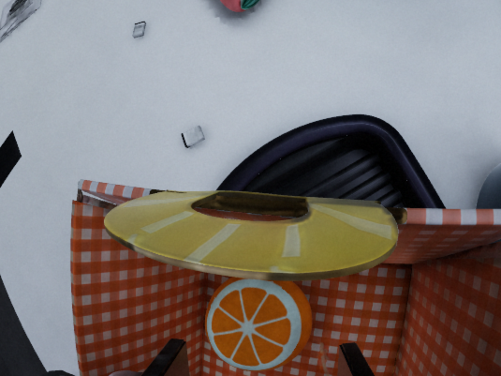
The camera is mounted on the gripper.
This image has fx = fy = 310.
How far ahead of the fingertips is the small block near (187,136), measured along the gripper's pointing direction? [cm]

12.4

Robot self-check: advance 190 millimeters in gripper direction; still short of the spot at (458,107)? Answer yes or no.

No

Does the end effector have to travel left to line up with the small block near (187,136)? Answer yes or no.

Yes

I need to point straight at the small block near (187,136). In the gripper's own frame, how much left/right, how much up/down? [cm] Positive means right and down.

(-6.8, -11.9)

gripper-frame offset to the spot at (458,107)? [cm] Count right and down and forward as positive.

(16.2, -14.3, 10.5)

